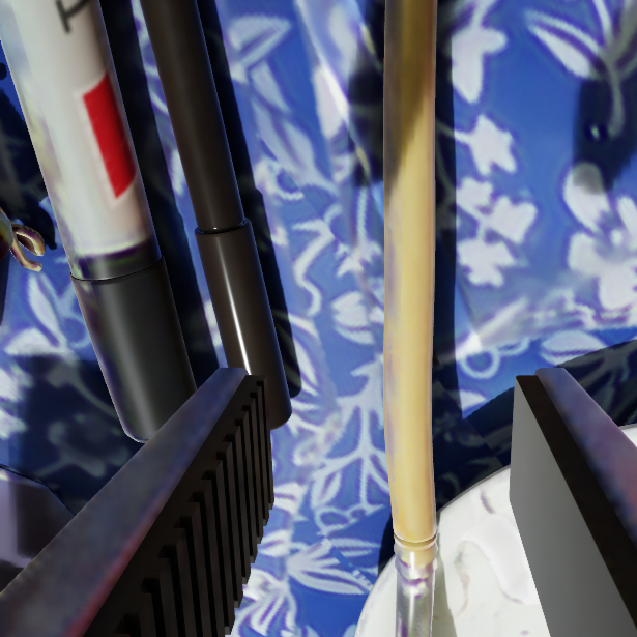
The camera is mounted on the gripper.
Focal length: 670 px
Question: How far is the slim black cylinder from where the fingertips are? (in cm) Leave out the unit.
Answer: 5.6

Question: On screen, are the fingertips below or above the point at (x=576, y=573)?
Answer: Above

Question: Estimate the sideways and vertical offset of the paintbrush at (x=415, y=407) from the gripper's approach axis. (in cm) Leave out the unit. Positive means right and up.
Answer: 0.5, -1.1

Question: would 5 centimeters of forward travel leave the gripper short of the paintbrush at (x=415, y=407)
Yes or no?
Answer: No

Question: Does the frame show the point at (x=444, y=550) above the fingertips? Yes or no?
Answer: No

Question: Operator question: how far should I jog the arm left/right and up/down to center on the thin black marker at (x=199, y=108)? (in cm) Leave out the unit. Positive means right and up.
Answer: -3.6, 4.7

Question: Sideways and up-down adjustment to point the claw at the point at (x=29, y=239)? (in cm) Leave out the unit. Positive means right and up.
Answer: -7.7, 2.1

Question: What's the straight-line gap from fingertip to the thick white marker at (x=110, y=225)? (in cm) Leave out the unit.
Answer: 7.0

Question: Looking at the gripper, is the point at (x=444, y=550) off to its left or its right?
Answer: right

